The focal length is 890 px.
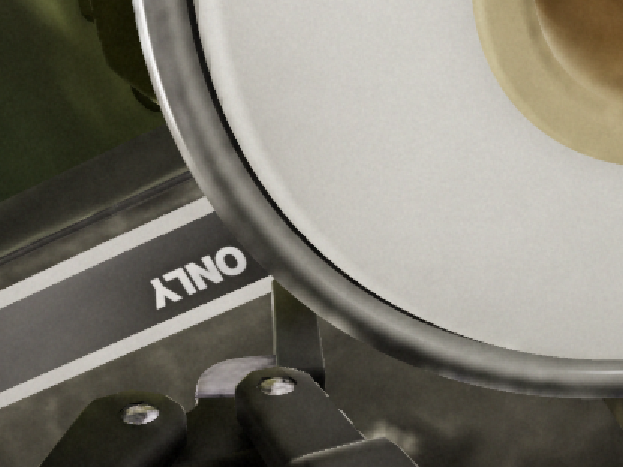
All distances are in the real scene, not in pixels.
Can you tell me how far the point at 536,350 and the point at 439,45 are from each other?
3.3 centimetres

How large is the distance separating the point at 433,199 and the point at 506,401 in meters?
0.194

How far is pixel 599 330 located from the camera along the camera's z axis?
3.50 inches

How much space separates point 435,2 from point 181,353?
188mm

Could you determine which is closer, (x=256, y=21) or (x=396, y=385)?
(x=256, y=21)

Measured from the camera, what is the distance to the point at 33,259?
0.755ft

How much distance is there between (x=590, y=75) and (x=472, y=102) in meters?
0.013

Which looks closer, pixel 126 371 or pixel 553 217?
pixel 553 217

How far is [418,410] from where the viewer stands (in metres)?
0.262

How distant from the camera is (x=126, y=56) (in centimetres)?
67.4

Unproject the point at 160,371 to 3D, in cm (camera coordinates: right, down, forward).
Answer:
(-4.3, 3.9, 25.0)

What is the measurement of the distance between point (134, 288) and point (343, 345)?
60 millimetres

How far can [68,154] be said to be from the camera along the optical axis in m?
0.646

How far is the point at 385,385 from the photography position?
0.257 m

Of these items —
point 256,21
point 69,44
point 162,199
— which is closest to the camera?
point 256,21

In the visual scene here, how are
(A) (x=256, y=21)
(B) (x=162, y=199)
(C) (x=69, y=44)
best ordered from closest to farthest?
(A) (x=256, y=21) → (B) (x=162, y=199) → (C) (x=69, y=44)

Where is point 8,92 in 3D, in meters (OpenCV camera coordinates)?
(-0.206, -0.096, 0.591)

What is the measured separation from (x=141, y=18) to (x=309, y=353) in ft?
0.237

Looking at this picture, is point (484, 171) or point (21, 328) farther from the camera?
point (21, 328)

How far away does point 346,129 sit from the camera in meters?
0.077

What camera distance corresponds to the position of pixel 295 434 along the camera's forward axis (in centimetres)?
10.9

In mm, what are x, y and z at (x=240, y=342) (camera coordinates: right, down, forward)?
(-20, 30, 247)

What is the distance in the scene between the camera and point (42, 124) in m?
0.623
